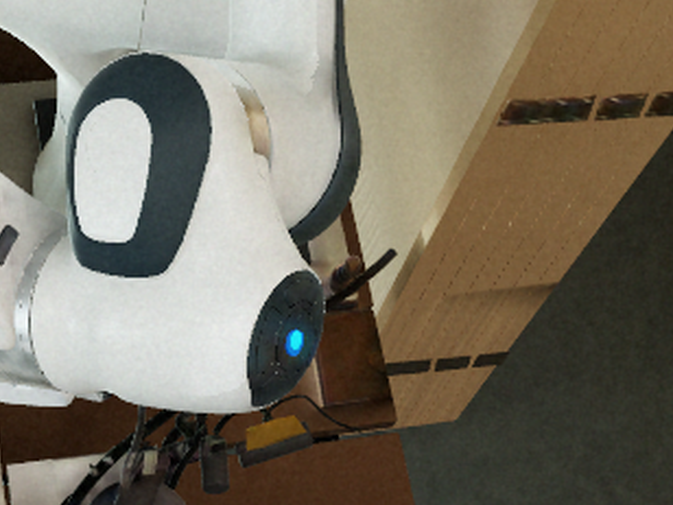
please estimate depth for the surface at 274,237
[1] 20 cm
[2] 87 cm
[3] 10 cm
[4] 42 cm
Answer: [2] 87 cm
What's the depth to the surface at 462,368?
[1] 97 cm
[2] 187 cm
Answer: [2] 187 cm
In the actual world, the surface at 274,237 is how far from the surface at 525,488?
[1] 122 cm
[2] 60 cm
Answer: [1] 122 cm
